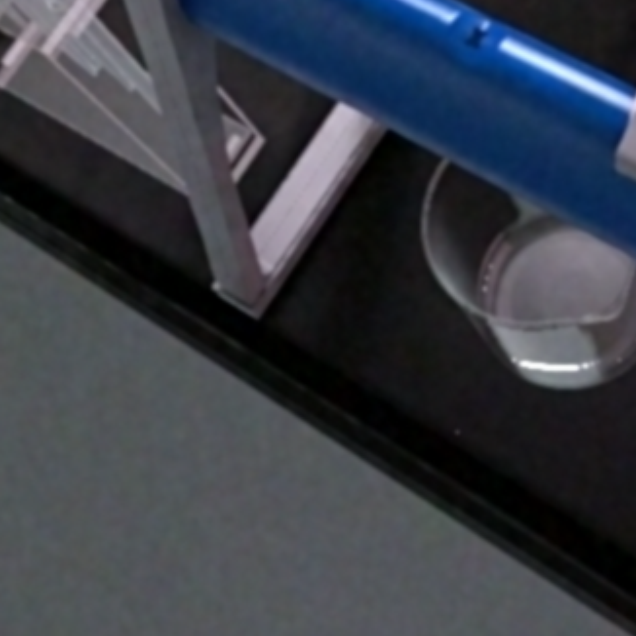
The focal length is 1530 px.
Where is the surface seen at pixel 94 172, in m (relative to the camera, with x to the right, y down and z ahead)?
(-0.116, -0.076, 0.803)

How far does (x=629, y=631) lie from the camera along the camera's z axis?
1.382 meters

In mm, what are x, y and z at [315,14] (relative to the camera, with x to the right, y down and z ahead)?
(-1, -100, 502)

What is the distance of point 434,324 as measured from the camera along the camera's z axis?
0.727m

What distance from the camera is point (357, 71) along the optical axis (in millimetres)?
514

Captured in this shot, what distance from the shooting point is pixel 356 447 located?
150.1 cm

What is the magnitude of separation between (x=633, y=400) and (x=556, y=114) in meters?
0.266

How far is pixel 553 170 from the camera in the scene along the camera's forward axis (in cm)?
48.4

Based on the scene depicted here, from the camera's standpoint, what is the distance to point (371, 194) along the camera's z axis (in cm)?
75.5

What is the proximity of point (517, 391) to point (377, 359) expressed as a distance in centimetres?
6.9

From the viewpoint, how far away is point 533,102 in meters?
0.456

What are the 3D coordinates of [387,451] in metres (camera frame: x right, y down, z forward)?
(0.063, 0.120, 1.407)

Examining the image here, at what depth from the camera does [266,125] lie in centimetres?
78.2

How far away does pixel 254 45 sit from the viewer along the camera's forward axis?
54.4 cm
